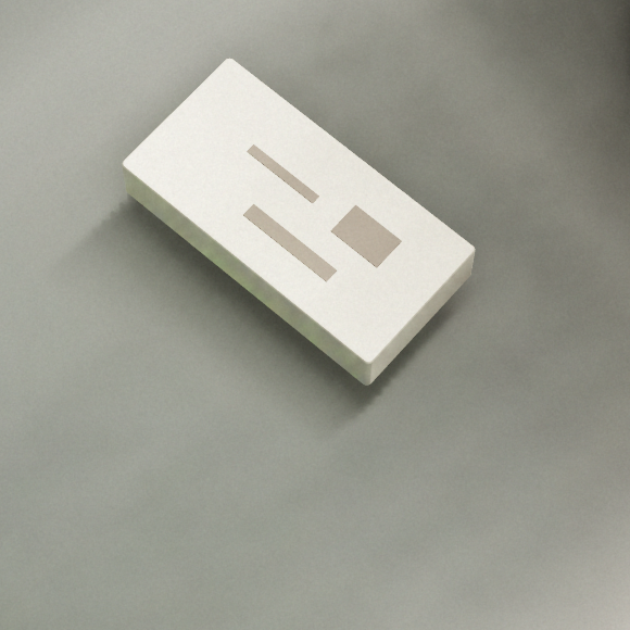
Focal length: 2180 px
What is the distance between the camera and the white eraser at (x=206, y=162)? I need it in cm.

In this image, the depth of the white eraser at (x=206, y=162) is roughly 39.8 cm.

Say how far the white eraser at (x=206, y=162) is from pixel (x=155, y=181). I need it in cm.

Taking depth into account, the white eraser at (x=206, y=162) and pixel (x=155, y=181) are 1.0 cm apart.

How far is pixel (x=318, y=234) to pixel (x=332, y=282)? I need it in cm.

Going straight from pixel (x=318, y=234) to pixel (x=332, y=282) covers 1.0 cm.

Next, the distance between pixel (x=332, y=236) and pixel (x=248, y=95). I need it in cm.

Going straight from pixel (x=332, y=236) to pixel (x=248, y=95) covers 3.3 cm.

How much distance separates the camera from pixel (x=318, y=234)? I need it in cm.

Pixel (x=318, y=234) has a depth from the camera of 39.3 cm.

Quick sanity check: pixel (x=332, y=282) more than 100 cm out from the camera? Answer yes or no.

No

